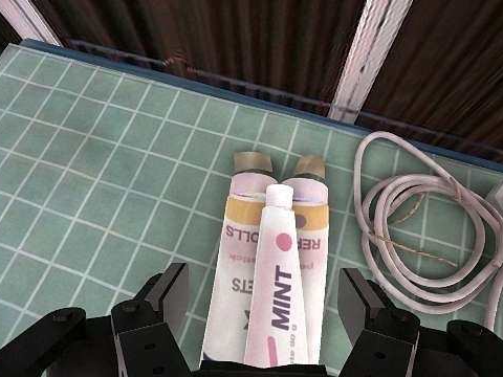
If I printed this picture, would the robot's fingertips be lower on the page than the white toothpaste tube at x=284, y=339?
no
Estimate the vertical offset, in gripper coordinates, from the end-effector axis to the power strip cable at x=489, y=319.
9.3 centimeters down
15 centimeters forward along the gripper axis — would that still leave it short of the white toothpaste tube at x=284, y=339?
no
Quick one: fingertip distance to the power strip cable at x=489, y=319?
roughly 25.9 centimeters
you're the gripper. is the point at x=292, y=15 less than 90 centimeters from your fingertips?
yes
